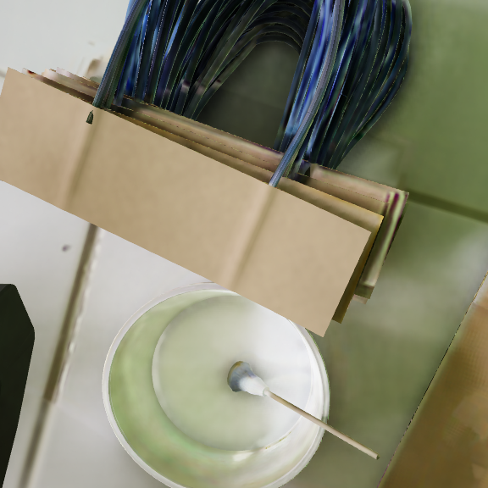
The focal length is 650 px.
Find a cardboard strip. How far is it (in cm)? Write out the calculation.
Position in the image: (150, 170)
Edge pixels: (144, 248), (190, 149)
Size in the image = √((190 − 144)² + (248 − 149)²) = 109 px
True size ≈ 4.5 cm
Distance from the camera = focal length × true size / size in the image = 650 × 4.5 / 109 = 26.8 cm
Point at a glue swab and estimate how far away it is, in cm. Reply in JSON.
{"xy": [243, 374], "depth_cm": 33.3}
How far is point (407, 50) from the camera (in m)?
0.312
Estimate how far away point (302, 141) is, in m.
0.250
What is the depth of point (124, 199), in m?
0.260
